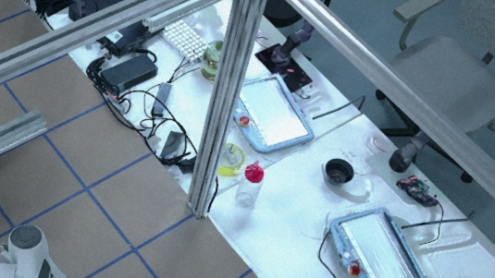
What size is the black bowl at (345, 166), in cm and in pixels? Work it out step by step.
Real size ~ 9.2 cm
Edge pixels: (332, 158), (344, 183)
Size in the image = sqrt((344 - 332)**2 + (183 - 158)**2) = 28 px
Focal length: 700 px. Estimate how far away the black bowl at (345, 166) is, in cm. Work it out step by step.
Distance from the camera = focal length * real size / size in the image = 700 * 9.2 / 28 = 230.0 cm
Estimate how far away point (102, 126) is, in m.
2.20
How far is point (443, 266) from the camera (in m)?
2.19
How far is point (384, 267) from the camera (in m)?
2.11
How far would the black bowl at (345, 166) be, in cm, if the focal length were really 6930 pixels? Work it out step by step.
Distance from the camera = focal length * real size / size in the image = 6930 * 9.2 / 28 = 2277.0 cm
